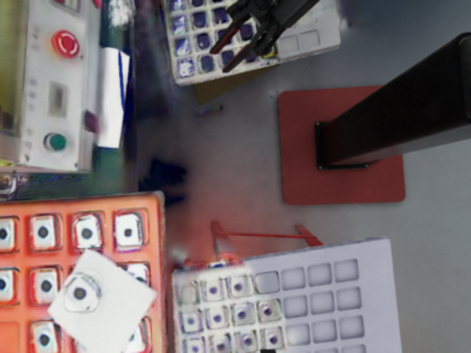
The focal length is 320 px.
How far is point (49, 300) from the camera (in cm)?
49.3
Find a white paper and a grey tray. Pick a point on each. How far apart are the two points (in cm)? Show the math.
White paper: pixel (132, 298), depth ~ 48.6 cm
Grey tray: pixel (340, 313), depth ~ 70.5 cm
Difference across the image ~ 43.7 cm
Depth difference = 70.5 - 48.6 = 21.9 cm
Total distance = sqrt(difference across the image**2 + depth difference**2) = sqrt(43.7**2 + 21.9**2) = 48.9 cm
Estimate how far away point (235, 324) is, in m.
0.730
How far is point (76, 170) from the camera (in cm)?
48.2
